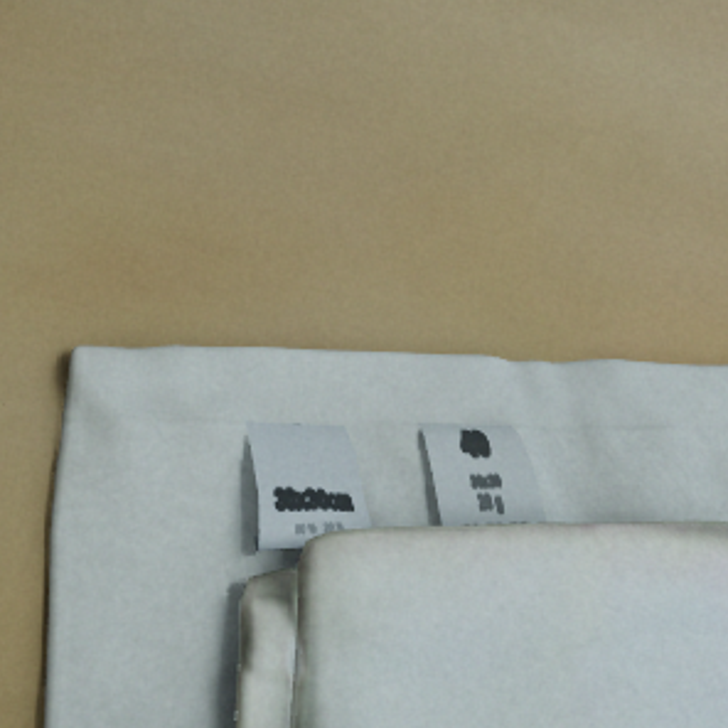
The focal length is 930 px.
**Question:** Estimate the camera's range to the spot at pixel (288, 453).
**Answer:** About 27.2 cm.

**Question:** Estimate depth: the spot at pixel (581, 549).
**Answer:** About 27.2 cm.

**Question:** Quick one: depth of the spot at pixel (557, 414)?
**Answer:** About 32.0 cm.

